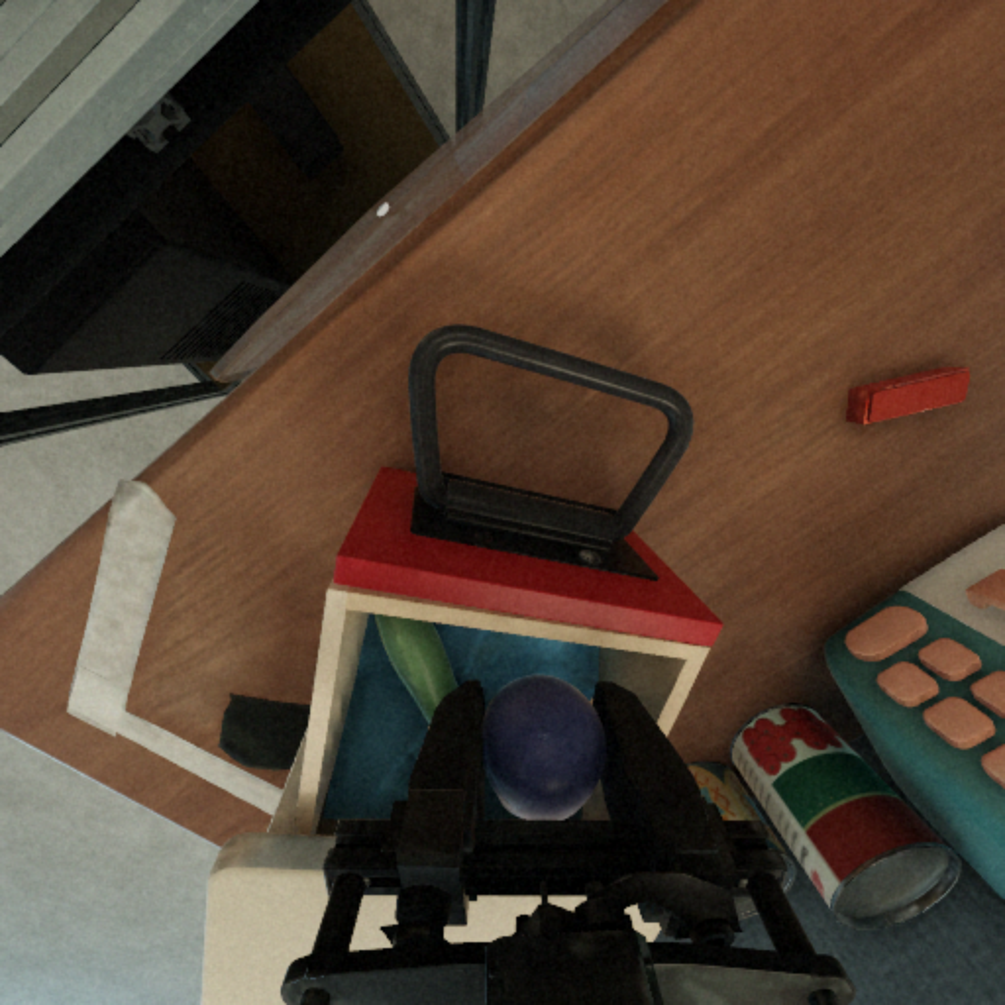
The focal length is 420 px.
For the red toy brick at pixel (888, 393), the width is 1.7 cm.
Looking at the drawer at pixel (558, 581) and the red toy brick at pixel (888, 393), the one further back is the red toy brick.
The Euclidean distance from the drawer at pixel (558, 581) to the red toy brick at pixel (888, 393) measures 17.9 cm.
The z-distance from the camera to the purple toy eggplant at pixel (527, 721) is 10.8 cm.
